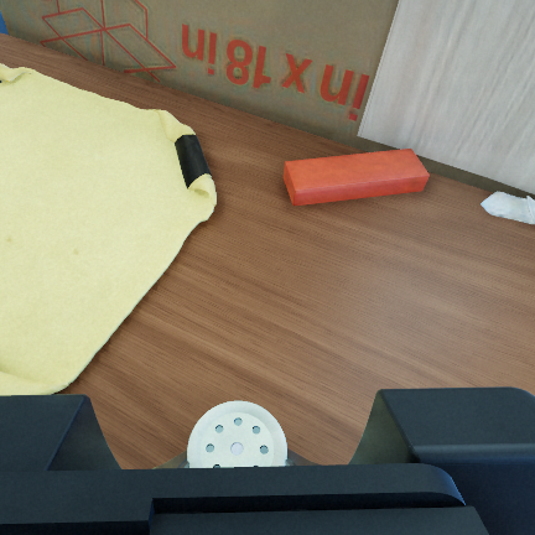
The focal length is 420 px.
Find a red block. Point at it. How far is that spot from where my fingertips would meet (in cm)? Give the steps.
Where the fingertips would meet: at (234, 455), depth ≈ 15.3 cm
Red block: at (362, 167), depth ≈ 26.7 cm
Ahead = object depth − fingertip depth = 26.7 − 15.3 = 11.4 cm
Right of the fingertips ≈ 7.8 cm
Down from the fingertips ≈ -13.2 cm
Distance = √(ahead² + right² + down²) = √(11.4² + 7.8² + (-13.2)²) = 19.1 cm
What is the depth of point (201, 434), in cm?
12.6
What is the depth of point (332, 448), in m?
0.176
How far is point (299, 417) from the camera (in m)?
0.184
